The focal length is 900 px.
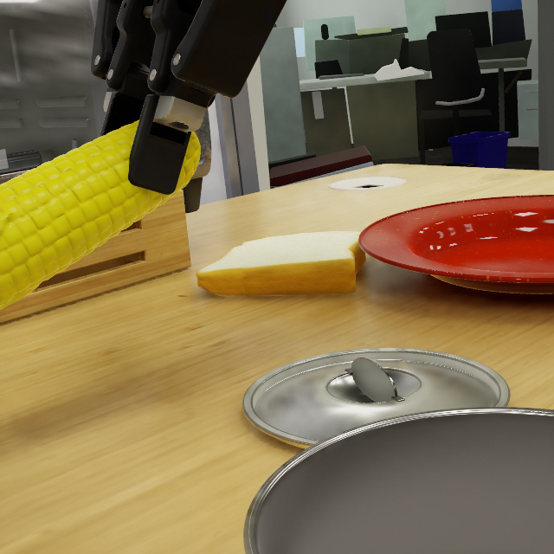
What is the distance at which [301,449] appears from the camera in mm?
376

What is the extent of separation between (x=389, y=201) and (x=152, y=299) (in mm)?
386

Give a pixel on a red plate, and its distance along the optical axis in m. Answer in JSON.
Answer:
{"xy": [517, 259], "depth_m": 0.649}

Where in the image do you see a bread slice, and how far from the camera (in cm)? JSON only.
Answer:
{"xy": [292, 273], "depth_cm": 60.6}

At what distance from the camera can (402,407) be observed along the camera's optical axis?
0.389 metres

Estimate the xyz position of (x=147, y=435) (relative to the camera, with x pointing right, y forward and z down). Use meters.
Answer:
(-0.058, 0.403, 0.071)

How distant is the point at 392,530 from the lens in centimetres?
26.4

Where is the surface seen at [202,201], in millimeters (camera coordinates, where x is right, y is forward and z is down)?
(-89, 1081, -91)

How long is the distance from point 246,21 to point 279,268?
0.285m

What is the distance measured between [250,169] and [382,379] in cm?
75.1

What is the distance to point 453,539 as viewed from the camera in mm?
269

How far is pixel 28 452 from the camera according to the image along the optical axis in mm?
396

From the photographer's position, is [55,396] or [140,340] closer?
[55,396]

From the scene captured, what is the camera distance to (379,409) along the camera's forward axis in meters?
0.388

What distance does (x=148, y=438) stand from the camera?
1.313 ft

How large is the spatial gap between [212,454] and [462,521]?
13.8cm

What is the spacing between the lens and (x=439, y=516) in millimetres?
267

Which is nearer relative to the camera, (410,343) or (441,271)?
(410,343)
